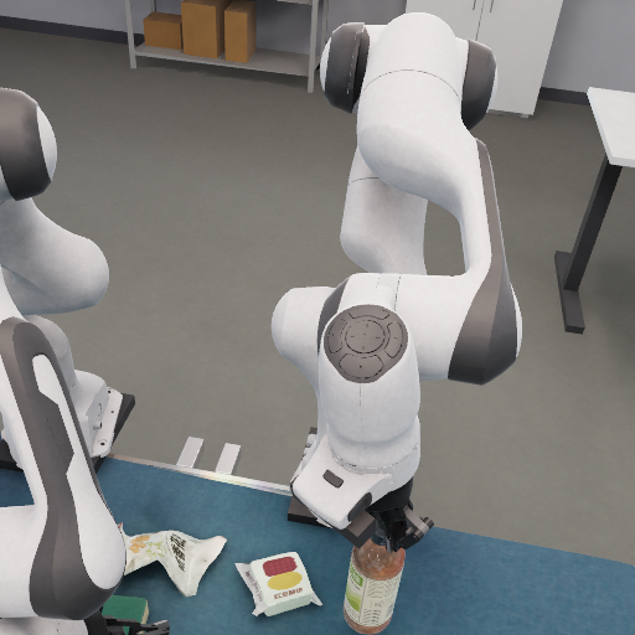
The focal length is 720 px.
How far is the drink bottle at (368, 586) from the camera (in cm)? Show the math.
Real size: about 6.2 cm
Edge pixels: (347, 581), (396, 593)
Size in pixels = sqrt((396 - 347)^2 + (593 - 581)^2) = 50 px
Distance = focal length * real size / size in pixels = 720 * 6.2 / 50 = 89.3 cm
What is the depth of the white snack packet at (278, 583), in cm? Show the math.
Real size: about 8.3 cm
Edge pixels: (272, 555), (284, 611)
Size in pixels = sqrt((284 - 272)^2 + (611 - 555)^2) = 57 px
Distance = focal length * real size / size in pixels = 720 * 8.3 / 57 = 104.8 cm
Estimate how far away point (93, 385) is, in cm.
121.5
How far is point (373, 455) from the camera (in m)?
0.640
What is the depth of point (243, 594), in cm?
104.8
